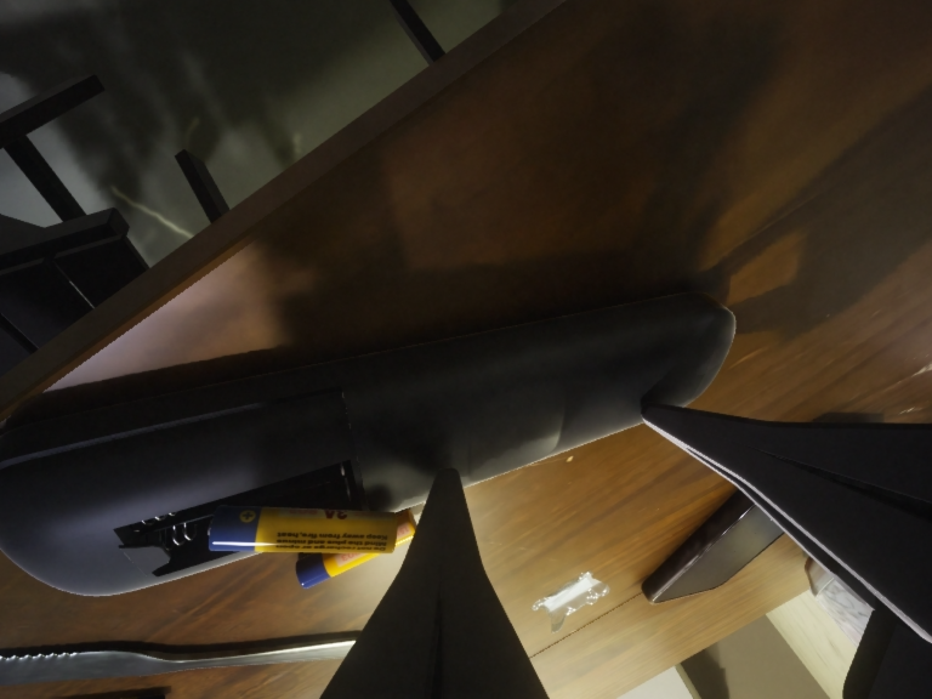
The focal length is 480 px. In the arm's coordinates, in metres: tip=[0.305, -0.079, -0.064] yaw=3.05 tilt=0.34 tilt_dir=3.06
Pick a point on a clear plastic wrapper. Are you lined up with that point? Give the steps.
Clear plastic wrapper: at (573, 600)
Where the gripper would land: (444, 469)
Offset right in the picture: about 0.085 m
Offset up in the picture: about -0.209 m
Picture right, in the arm's axes = (cos(yaw), sin(yaw)) = (cos(3.05), sin(3.05)) = (-0.996, 0.091)
Picture up, in the arm's axes = (-sin(yaw), cos(yaw)) = (-0.091, -0.996)
Move = offset right * picture right + offset up * picture up = 0.085 * (-0.996, 0.091) + (-0.209) * (-0.091, -0.996) = (-0.066, 0.216) m
Goal = tip + move = (0.305, -0.079) + (-0.066, 0.216) = (0.239, 0.137) m
Length of the move = sqrt((-0.066)^2 + 0.216^2) = 0.226 m
Lined up (within 0.02 m)? 0.226 >= 0.02, so no
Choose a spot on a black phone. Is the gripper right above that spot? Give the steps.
Black phone: at (705, 564)
Where the gripper would land: (444, 469)
Offset right in the picture: about 0.177 m
Offset up in the picture: about -0.206 m
Picture right, in the arm's axes = (cos(yaw), sin(yaw)) = (cos(3.05), sin(3.05)) = (-0.996, 0.091)
Picture up, in the arm's axes = (-sin(yaw), cos(yaw)) = (-0.091, -0.996)
Move = offset right * picture right + offset up * picture up = 0.177 * (-0.996, 0.091) + (-0.206) * (-0.091, -0.996) = (-0.158, 0.221) m
Goal = tip + move = (0.305, -0.079) + (-0.158, 0.221) = (0.147, 0.142) m
Length of the move = sqrt((-0.158)^2 + 0.221^2) = 0.272 m
Lined up (within 0.02 m)? 0.272 >= 0.02, so no
